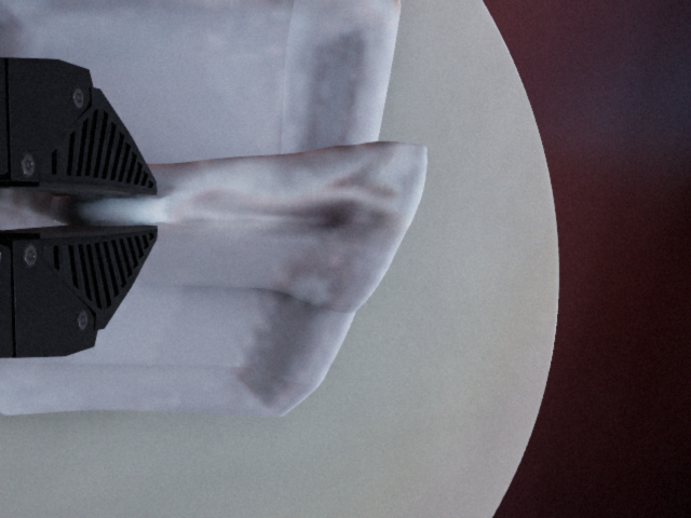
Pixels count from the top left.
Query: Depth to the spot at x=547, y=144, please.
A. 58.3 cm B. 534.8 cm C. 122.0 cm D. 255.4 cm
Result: C. 122.0 cm
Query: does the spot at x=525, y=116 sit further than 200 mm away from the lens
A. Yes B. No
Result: A. Yes
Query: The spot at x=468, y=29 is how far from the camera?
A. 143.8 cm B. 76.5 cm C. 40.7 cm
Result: C. 40.7 cm
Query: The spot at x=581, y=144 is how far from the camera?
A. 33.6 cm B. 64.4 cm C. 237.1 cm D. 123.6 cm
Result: D. 123.6 cm
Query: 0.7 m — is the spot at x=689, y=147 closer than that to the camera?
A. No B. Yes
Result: A. No
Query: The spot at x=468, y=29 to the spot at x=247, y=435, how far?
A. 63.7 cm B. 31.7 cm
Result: B. 31.7 cm
